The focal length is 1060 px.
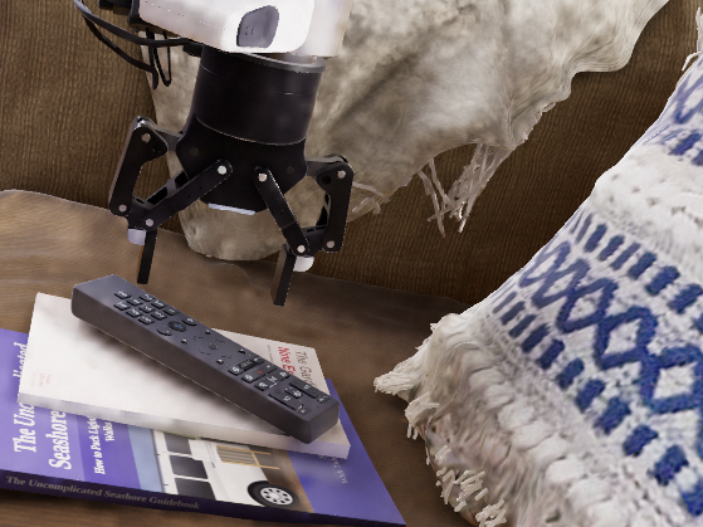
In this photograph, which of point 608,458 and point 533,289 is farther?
point 533,289

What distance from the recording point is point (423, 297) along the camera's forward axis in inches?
36.63

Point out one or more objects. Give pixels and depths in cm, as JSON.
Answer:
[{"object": "blue book", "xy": [245, 487], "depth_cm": 54.6}, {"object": "black remote control", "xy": [125, 302], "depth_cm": 63.2}]

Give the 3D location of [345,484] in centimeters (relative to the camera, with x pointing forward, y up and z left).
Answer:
(58.2, -12.1, 0.4)

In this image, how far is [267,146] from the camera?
0.651 m

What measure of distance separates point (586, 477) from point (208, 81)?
0.304 meters

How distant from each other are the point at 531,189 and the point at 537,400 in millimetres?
416

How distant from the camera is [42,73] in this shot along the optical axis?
859 millimetres

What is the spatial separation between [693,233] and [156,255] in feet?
1.306

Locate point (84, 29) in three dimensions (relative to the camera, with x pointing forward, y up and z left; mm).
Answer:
(843, 190, 215)

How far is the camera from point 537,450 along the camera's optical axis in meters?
0.549

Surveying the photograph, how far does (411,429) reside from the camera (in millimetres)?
694

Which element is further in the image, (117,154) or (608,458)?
(117,154)

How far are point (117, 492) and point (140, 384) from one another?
0.102 metres

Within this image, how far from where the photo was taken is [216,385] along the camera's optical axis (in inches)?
23.55

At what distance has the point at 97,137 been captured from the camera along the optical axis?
2.883ft

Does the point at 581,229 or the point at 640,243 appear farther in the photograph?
the point at 581,229

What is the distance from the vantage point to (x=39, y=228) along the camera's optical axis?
2.588 feet
